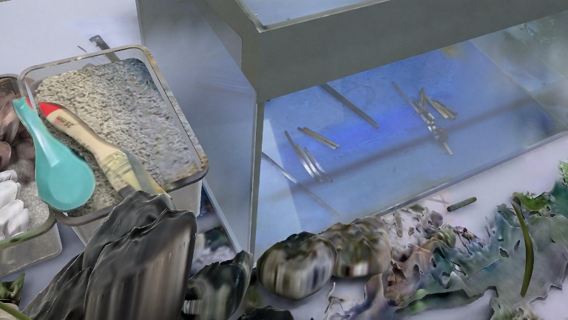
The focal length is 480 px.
<question>Checking: how far is the paint brush at column 128, row 172 from my camera right now, in millimetres?</question>
<answer>361 mm</answer>
<question>Taking depth into account, what's the distance between the teal plastic spoon at column 59, row 178 and point column 170, row 144, in millimetres?</question>
<answer>89 mm</answer>
<question>Say the depth of point column 273, row 288. In millimetres, please.</question>
<answer>368 mm</answer>
<question>Compute the depth of the teal plastic spoon at column 59, row 178 in camera coordinates. In millimetres, please.</question>
<answer>361 mm</answer>
<question>what depth is point column 283, row 89 at
In millimetres, please.</question>
<answer>263 mm</answer>
<question>Estimate depth: the leafy plant at column 495, row 278. In millimetres, please.</question>
<answer>414 mm</answer>
<question>What's the range from the camera to point column 398, row 275, in millimetres?</question>
<answer>409 mm</answer>
<question>I'd like the distance from the camera to point column 127, row 285. In millimetres, please.</question>
<answer>279 mm</answer>
